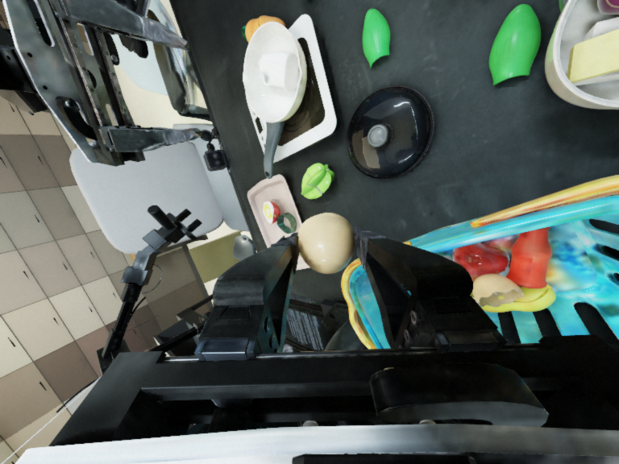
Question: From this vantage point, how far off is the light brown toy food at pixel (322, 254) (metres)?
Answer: 0.122

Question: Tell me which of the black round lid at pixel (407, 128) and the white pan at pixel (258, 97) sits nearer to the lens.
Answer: black round lid

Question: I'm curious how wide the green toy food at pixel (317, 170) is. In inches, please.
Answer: 1.9

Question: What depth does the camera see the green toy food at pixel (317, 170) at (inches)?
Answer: 12.9

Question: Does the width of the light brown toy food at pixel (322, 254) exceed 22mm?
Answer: Yes.

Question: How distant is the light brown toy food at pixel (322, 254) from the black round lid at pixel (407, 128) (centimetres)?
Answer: 22.5

